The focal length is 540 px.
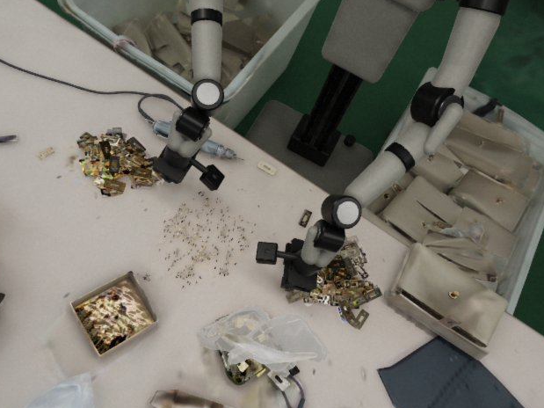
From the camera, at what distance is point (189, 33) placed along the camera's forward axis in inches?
83.62

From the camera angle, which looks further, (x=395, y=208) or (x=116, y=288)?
(x=395, y=208)

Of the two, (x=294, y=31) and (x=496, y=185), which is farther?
(x=294, y=31)

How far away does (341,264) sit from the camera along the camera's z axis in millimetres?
1271

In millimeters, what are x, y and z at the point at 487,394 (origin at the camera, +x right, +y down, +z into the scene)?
(481, 425, 1214)

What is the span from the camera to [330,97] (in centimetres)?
172.2

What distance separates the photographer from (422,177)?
192.7 cm

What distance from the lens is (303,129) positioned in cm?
191.8

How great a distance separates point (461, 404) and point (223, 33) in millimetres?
1494

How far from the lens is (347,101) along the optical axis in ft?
5.517

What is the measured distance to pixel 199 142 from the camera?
1.105 meters

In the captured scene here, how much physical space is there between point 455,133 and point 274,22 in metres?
0.912

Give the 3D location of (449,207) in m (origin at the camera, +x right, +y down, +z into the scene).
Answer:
(0.604, 0.014, 1.853)

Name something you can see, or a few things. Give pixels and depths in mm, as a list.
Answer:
- beige box [437,287]: 1247 mm
- dark grey cord [156,94]: 1331 mm

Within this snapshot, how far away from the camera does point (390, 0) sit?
1.195 metres

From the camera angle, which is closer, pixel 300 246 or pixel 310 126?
pixel 300 246

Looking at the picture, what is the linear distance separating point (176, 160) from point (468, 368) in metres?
0.800

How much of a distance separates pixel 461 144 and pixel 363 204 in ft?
3.292
